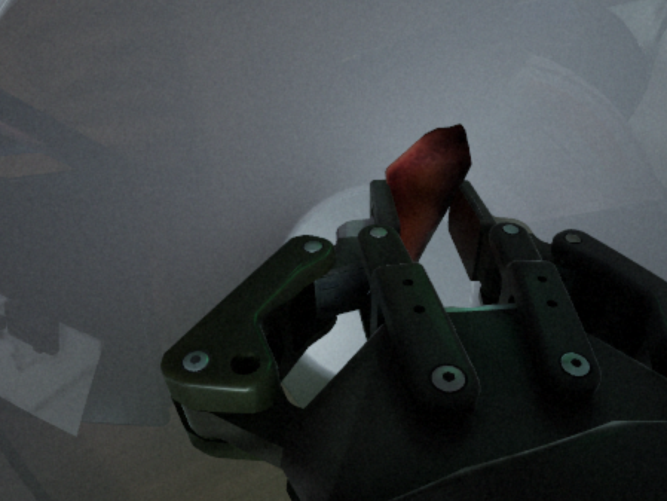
**Could you estimate how far pixel (430, 480) is from the camera, in m?**
0.064 meters

**What's the depth of pixel (643, 348) in this frame, in m?**
0.095 meters

**Tell me how far into the scene pixel (539, 298) sits, measured from the camera. Use m.**
0.092 meters

